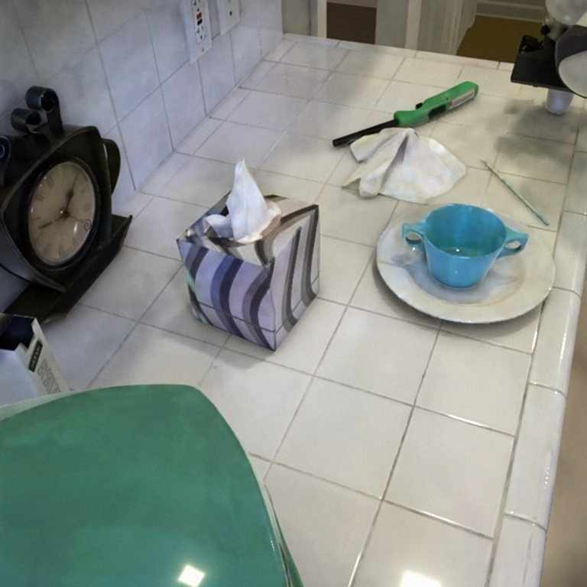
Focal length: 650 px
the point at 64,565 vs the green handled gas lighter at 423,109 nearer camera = point at 64,565
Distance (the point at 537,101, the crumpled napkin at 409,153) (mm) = 300
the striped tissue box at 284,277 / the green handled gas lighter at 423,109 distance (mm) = 511
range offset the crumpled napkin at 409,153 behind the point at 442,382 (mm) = 267
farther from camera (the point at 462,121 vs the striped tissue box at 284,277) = point at 462,121
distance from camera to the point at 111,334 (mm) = 758
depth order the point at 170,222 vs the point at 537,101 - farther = point at 537,101
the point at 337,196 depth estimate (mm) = 929
